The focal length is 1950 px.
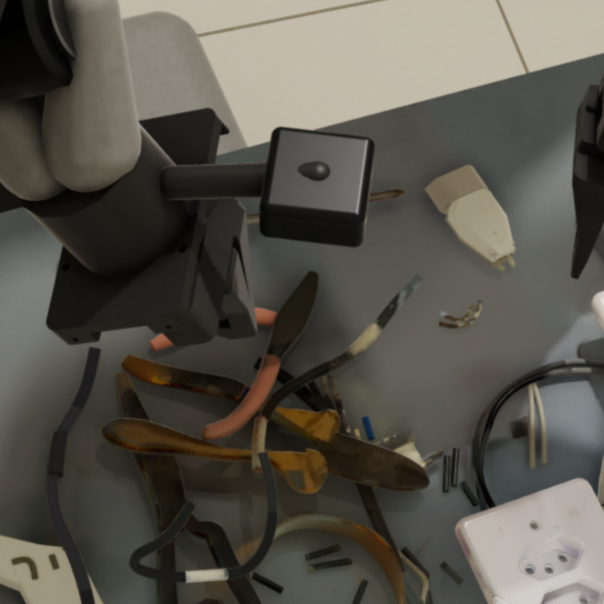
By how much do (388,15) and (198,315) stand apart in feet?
4.318

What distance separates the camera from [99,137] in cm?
75.1

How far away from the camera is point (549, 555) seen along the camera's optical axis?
97.0 centimetres

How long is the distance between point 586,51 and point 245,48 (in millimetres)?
369

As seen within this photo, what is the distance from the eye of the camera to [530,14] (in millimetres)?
2092

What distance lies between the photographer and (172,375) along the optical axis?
1006mm

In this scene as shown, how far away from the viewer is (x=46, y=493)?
3.178 feet

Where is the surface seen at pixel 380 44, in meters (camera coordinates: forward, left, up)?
(2.042, -0.083, 0.270)

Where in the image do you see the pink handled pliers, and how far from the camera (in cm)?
[304, 294], 104.3 cm

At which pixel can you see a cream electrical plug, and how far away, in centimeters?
(495, 241), 107.1 centimeters

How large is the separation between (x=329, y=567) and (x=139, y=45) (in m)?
0.869

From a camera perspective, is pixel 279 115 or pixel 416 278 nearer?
pixel 416 278

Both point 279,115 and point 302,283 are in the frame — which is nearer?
point 302,283

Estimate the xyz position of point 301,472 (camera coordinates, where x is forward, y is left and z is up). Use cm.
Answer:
(98.1, 0.0, -8.6)

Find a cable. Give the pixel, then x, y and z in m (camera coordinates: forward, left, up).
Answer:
(362, 341), at (1.035, -0.032, -0.021)

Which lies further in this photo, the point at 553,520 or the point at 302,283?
the point at 302,283

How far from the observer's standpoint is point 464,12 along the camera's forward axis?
6.821ft

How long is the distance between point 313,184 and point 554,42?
4.461ft

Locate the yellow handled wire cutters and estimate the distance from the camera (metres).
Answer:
[308,468], 0.982 metres

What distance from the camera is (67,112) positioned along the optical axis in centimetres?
74.9

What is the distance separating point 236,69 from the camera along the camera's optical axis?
78.66 inches
